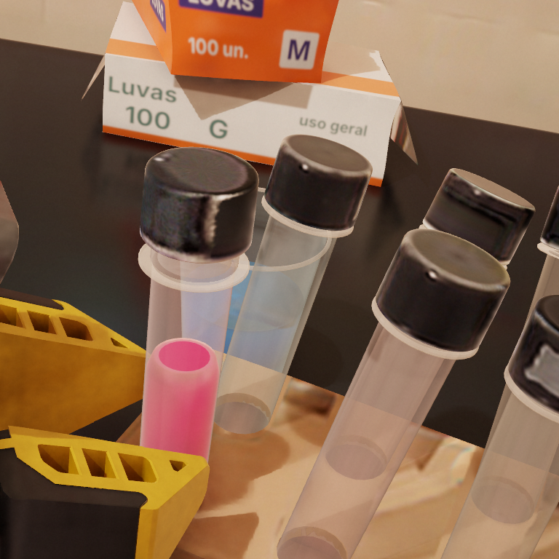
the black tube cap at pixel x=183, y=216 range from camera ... 26 cm
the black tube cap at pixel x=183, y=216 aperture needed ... 3 cm
